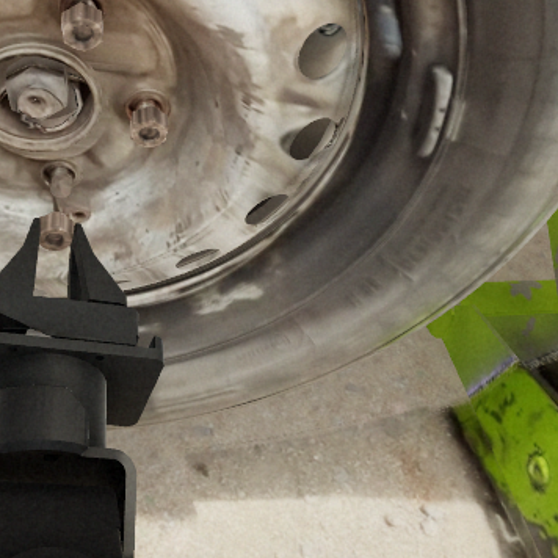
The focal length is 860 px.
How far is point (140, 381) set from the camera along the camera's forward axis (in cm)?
41.7

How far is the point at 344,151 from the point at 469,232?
0.09 meters

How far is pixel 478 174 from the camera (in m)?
0.49

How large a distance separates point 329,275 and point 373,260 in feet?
0.10

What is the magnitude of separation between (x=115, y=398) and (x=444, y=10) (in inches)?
9.81

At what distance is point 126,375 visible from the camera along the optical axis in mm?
411

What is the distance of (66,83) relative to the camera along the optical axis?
1.526ft

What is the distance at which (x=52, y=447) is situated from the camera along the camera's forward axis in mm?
357

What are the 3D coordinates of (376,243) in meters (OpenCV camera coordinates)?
(0.060, -0.022, 0.539)

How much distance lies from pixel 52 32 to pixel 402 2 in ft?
0.59

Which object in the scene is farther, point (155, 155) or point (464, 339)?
point (464, 339)

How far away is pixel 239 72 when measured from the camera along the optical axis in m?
0.42

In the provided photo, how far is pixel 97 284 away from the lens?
0.42 meters

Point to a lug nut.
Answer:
(54, 239)

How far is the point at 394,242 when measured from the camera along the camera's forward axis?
54.0cm

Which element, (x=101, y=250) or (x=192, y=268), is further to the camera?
(x=192, y=268)

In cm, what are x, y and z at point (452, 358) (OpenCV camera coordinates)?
(18.4, 8.3, 95.6)
